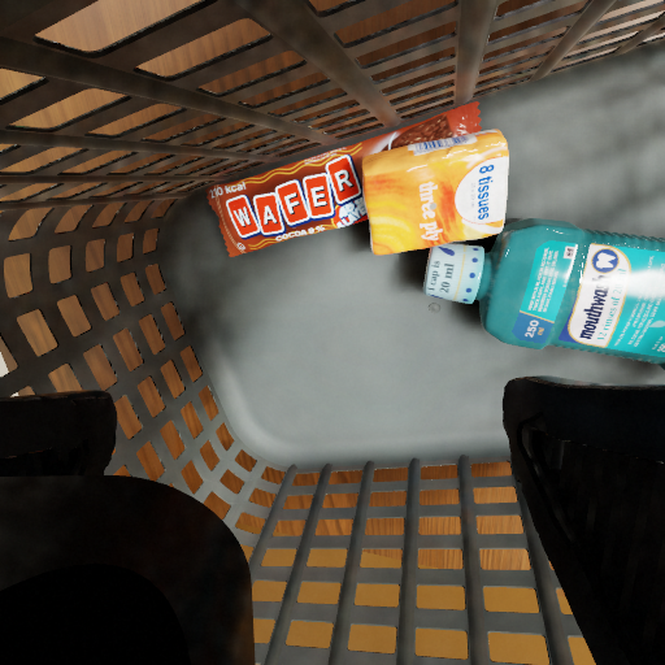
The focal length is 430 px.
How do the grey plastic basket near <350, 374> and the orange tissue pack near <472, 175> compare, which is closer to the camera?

orange tissue pack

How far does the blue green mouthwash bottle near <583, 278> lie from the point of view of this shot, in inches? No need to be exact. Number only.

9

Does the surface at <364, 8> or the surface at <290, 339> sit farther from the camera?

surface at <290, 339>

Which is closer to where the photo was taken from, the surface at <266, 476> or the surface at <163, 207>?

surface at <163, 207>

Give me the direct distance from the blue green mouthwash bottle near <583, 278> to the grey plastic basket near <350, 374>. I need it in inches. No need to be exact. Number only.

7

